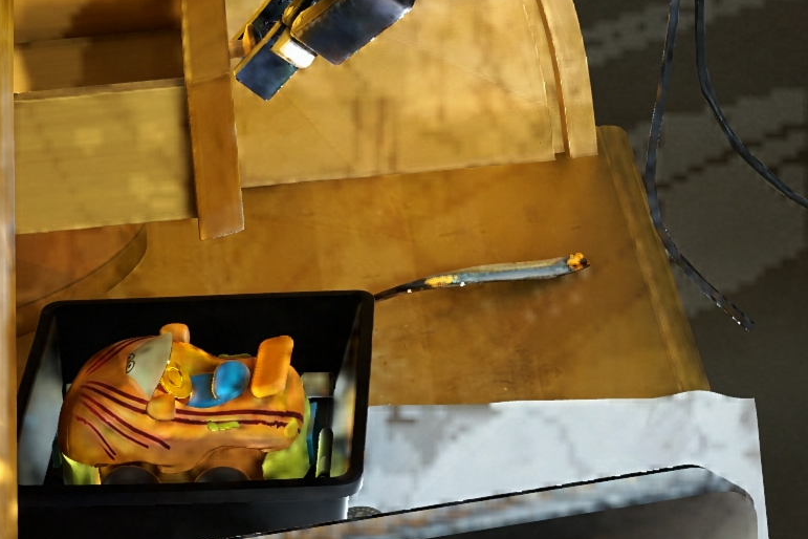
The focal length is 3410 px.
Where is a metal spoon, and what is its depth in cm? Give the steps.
Pixel: (509, 273)
Opposite edges: (383, 290), (588, 261)
Apparent size = √((588 - 383)² + (290 - 261)²) = 207 px
Actual size ≈ 11.4 cm
Distance from the camera = focal length · actual size / apparent size = 3410 · 11.4 / 207 = 187.8 cm
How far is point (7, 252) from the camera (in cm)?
114.0
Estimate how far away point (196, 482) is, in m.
1.551
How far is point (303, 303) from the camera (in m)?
1.684
